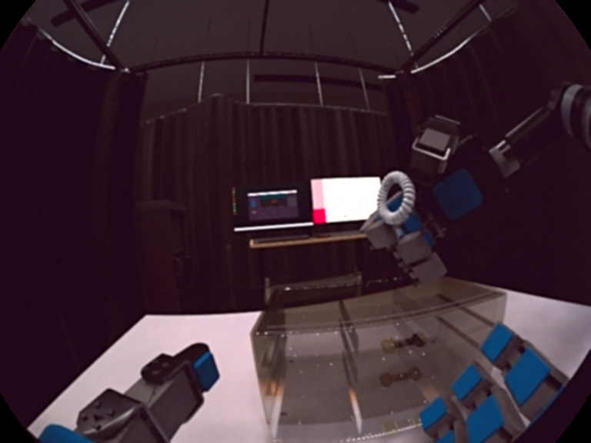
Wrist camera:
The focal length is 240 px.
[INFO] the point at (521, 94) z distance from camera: 0.76m.
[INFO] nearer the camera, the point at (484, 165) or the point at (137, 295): The point at (484, 165).
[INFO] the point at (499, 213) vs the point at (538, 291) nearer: The point at (538, 291).
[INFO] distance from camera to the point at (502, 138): 0.99m.
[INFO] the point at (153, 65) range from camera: 1.10m.
